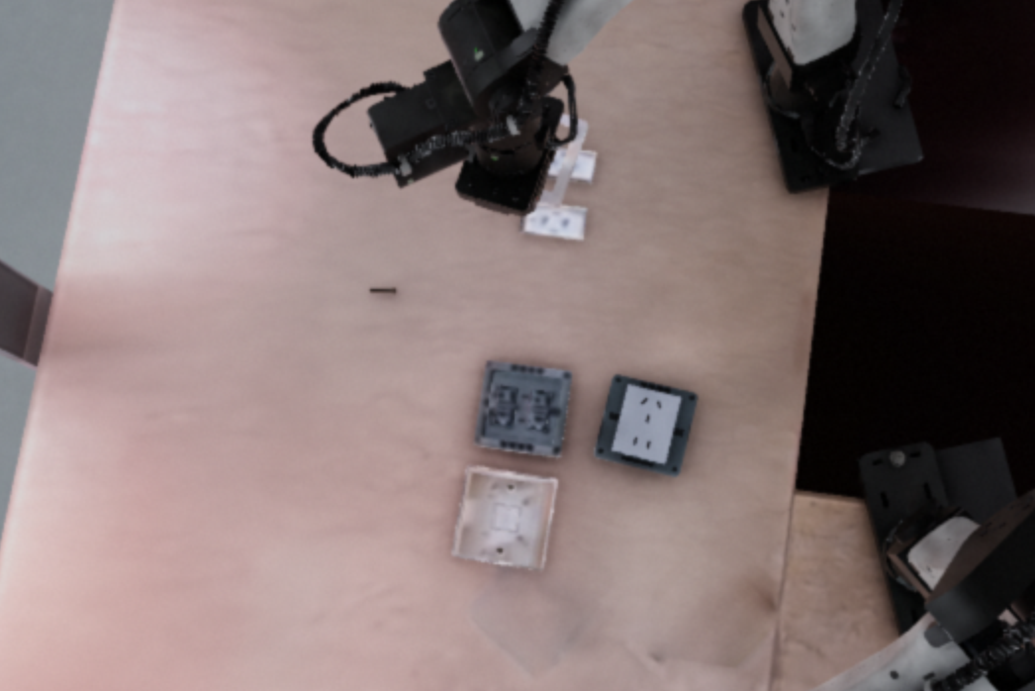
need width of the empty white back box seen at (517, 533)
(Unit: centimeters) 8.7
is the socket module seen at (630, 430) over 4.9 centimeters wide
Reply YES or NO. YES
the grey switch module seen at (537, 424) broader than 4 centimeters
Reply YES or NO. YES
